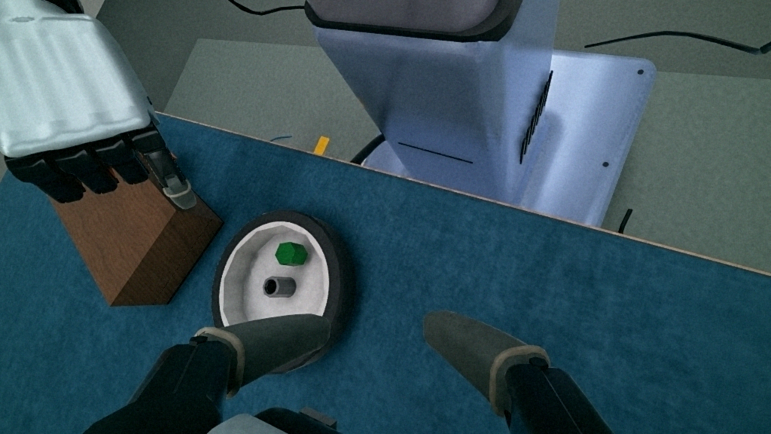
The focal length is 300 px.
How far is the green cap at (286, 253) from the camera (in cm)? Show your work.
Physical size: about 2.7 cm
Endpoints: (276, 252), (307, 256)
Size in the image = sqrt((307 - 276)^2 + (256 - 252)^2) = 31 px
Distance = focal length * physical size / size in the image = 300 * 2.7 / 31 = 26.1 cm
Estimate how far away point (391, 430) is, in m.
0.230
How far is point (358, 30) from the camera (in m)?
0.305
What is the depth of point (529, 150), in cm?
66.7
